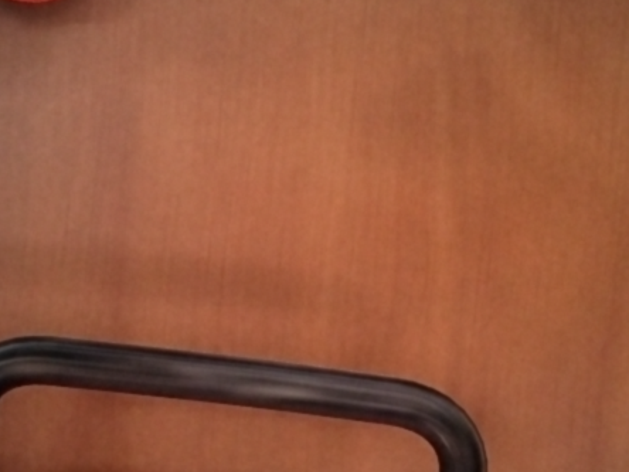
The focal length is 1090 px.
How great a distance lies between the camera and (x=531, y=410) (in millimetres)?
247

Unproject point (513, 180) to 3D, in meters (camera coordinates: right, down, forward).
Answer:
(0.045, -0.012, 0.248)

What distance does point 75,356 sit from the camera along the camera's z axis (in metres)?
0.194

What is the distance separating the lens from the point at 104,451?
0.783ft

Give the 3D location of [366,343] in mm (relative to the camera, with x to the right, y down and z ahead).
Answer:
(12, 24, 244)

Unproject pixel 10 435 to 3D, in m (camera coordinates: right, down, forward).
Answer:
(-0.067, 0.044, 0.237)

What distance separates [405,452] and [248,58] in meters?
0.095

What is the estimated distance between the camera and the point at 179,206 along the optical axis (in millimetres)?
241

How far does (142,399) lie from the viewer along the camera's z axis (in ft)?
0.786

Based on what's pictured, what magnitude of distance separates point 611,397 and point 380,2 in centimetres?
10.3

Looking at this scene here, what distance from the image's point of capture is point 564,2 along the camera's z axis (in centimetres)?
24.9

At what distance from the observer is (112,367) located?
0.194m

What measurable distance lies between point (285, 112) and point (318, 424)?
7.0 cm

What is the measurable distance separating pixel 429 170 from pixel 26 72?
3.61 inches

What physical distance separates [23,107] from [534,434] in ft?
0.444

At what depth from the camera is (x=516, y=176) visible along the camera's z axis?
9.75 inches

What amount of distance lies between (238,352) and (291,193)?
0.037 meters

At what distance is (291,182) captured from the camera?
0.799 feet
